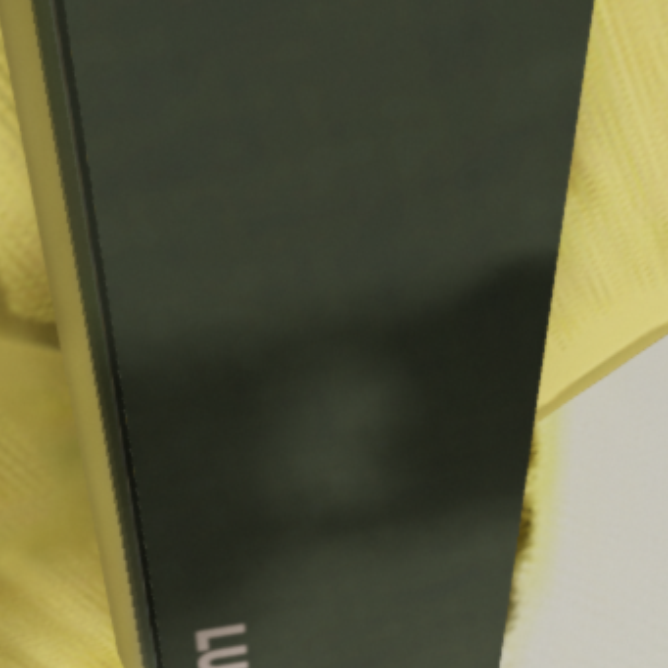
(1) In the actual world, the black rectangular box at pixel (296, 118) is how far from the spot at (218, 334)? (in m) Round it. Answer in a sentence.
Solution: The straight-line distance between the black rectangular box at pixel (296, 118) and the spot at (218, 334) is 0.03 m.
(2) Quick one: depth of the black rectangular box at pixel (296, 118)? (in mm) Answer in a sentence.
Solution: From the viewpoint of this photo, the black rectangular box at pixel (296, 118) is 132 mm away.
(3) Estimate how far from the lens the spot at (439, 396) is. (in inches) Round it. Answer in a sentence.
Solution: The distance from the camera to the spot at (439, 396) is 6 in.
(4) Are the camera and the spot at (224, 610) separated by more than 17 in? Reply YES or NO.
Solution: NO
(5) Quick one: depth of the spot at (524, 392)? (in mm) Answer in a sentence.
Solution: The spot at (524, 392) lies at roughly 165 mm from the camera.
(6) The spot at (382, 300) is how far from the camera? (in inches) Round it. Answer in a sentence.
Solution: The spot at (382, 300) has a depth from the camera of 6 in.
